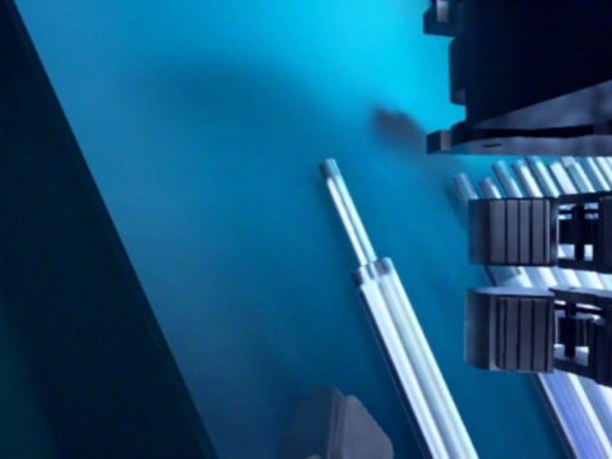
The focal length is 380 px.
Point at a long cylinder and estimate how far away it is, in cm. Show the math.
Location: (407, 358)
Edges: (369, 323), (410, 305)
Span in pixels = √((410 − 369)² + (323 − 305)²) = 45 px
Real span ≈ 1.5 cm
Depth = focal length × real span / span in pixels = 380 × 1.5 / 45 = 12.7 cm
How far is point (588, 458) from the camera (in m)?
0.140
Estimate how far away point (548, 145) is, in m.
0.063
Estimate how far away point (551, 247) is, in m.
0.121
